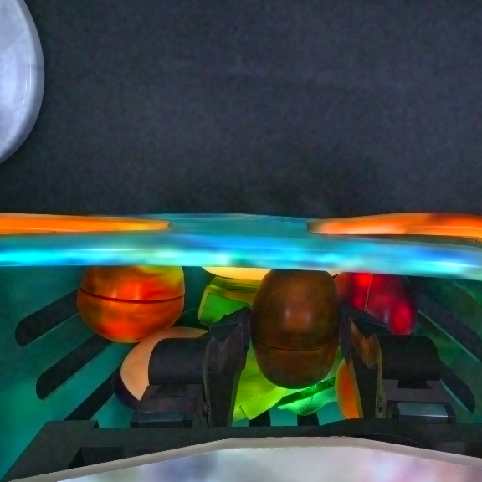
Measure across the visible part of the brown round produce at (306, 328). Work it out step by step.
Actual span ≈ 4.3 cm
Opposite edges: (250, 328), (339, 328)
Apparent span = 339 - 250 = 89 px
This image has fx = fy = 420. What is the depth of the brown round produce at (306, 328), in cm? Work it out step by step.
Distance from the camera = focal length · actual span / apparent span = 420 · 4.3 / 89 = 20.3 cm
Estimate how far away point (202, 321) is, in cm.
24.4
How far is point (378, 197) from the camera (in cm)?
25.9
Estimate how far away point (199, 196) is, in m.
0.259
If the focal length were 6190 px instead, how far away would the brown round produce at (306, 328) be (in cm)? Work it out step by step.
Distance from the camera = focal length · actual span / apparent span = 6190 · 4.3 / 89 = 299.1 cm
